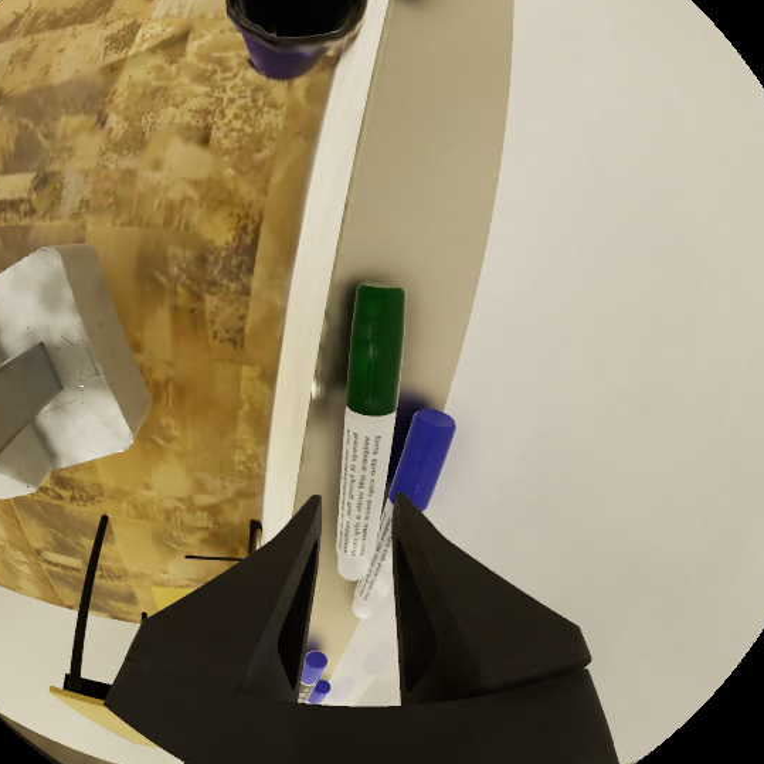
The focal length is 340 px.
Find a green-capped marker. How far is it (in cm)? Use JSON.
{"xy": [355, 552], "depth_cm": 13.3}
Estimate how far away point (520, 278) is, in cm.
10.2
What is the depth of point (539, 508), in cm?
8.3
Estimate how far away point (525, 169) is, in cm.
9.8
